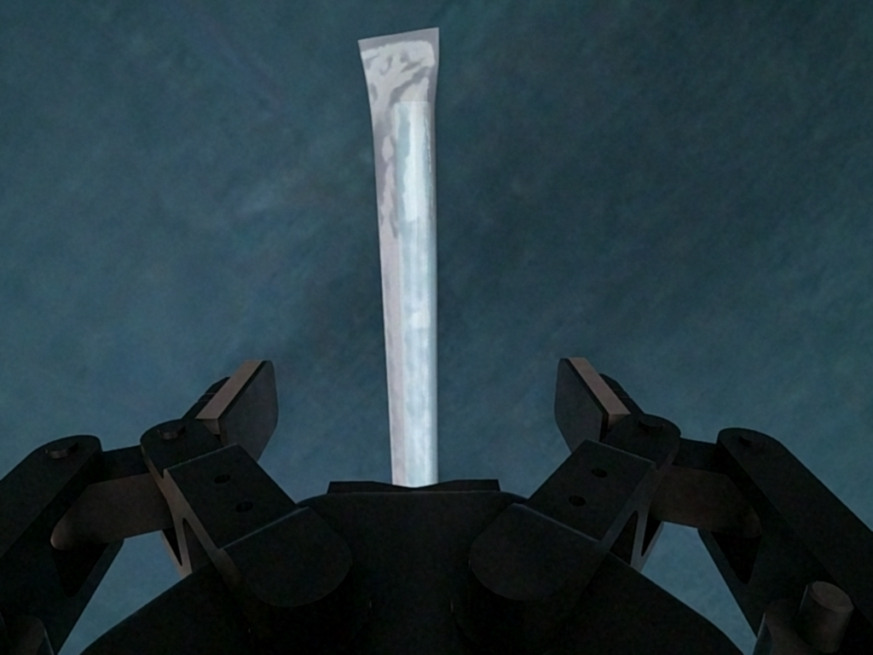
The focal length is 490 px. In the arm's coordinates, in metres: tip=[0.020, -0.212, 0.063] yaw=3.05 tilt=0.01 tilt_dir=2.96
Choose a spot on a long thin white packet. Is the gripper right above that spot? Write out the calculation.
Long thin white packet: at (407, 57)
Going straight down, the gripper lands at: (417, 368)
Offset right in the image ≈ -0.001 m
Offset up in the image ≈ 0.092 m
Image right, in the arm's axes = (cos(yaw), sin(yaw)) = (cos(3.05), sin(3.05)) = (-0.996, 0.091)
Image up, in the arm's axes = (-sin(yaw), cos(yaw)) = (-0.091, -0.996)
Move = offset right × image right + offset up × image up = -0.001 × (-0.996, 0.091) + 0.092 × (-0.091, -0.996) = (-0.007, -0.092) m
Goal = tip + move = (0.020, -0.212) + (-0.007, -0.092) = (0.013, -0.304) m
Distance to move = √((-0.007)² + (-0.092)²) = 0.092 m
Lined up (within 0.02 m)? 0.092 ≥ 0.02, so no
